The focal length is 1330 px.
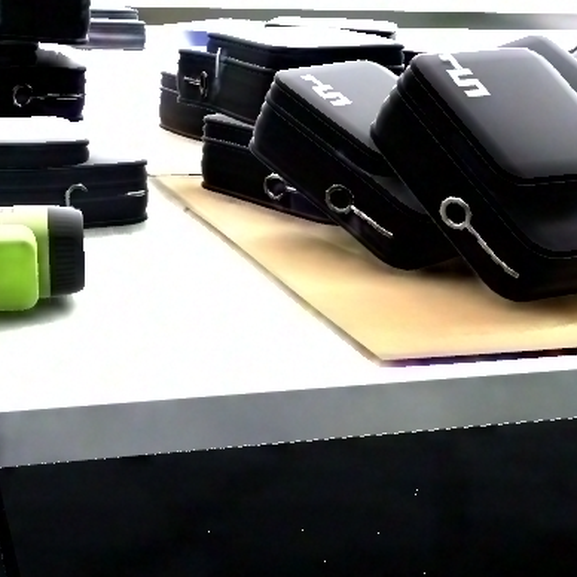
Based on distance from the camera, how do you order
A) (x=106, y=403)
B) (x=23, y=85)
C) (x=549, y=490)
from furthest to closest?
1. (x=549, y=490)
2. (x=23, y=85)
3. (x=106, y=403)

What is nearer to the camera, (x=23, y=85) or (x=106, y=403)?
(x=106, y=403)

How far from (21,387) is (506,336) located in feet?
0.989

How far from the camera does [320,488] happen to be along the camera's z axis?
235.3cm

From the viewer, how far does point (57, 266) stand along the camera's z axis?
0.823 metres

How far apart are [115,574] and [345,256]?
1151 millimetres

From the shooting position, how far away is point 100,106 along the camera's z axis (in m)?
1.668

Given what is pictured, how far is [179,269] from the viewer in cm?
94.4

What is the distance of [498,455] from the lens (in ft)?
8.363

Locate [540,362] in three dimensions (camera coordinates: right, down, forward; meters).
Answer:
(0.148, 0.043, 0.793)

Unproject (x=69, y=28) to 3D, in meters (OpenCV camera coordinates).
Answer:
(-0.190, -0.225, 1.149)

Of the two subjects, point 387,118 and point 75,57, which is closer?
point 387,118

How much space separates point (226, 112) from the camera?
115.5 cm

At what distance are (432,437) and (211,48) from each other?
1.568 m

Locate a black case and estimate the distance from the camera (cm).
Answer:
[543, 179], 88.2 cm

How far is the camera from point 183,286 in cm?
90.4

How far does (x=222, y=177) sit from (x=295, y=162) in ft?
0.577

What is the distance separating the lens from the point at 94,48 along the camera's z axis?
2.243 m
